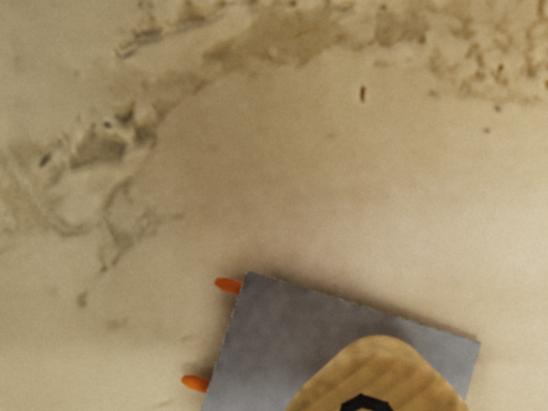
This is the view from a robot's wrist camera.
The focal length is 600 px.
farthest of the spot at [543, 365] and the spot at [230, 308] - The spot at [230, 308].
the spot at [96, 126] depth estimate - 8.4 in.
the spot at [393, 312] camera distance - 6.8 in.
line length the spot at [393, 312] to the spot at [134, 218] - 3.5 in.
